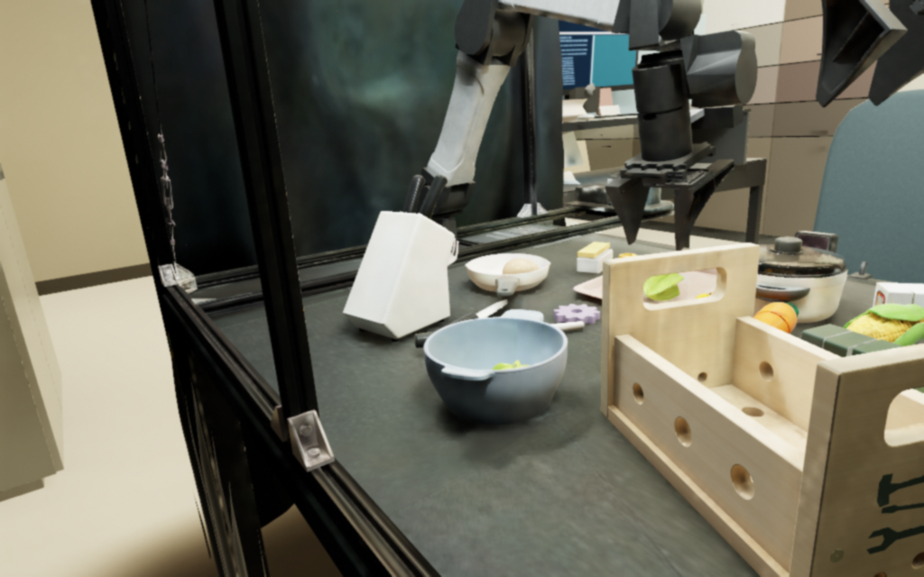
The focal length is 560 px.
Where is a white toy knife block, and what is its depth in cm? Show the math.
Pixel: (412, 277)
Edges: (387, 337), (431, 220)
Size in pixels = sqrt((431 - 387)^2 + (337 - 220)^2) = 125 px
True size: about 14.1 cm
Distance = focal length * true size / size in pixels = 560 * 14.1 / 125 = 63.2 cm
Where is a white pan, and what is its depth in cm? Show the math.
Pixel: (478, 274)
Edges: (468, 274), (547, 274)
Size in pixels = 547 - 468 = 79 px
True size: about 11.1 cm
Distance = focal length * true size / size in pixels = 560 * 11.1 / 79 = 78.7 cm
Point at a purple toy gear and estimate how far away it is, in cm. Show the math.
Pixel: (577, 313)
Edges: (554, 314), (600, 314)
Size in pixels = 600 - 554 = 46 px
True size: about 5.3 cm
Distance = focal length * true size / size in pixels = 560 * 5.3 / 46 = 64.5 cm
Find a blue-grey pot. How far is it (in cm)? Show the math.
Pixel: (520, 391)
Edges: (433, 385), (567, 353)
Size in pixels = sqrt((567 - 433)^2 + (385 - 353)^2) = 138 px
True size: about 11.0 cm
Distance = focal length * true size / size in pixels = 560 * 11.0 / 138 = 44.6 cm
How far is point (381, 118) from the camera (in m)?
1.109
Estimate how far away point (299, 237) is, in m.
1.035
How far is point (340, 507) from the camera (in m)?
0.333
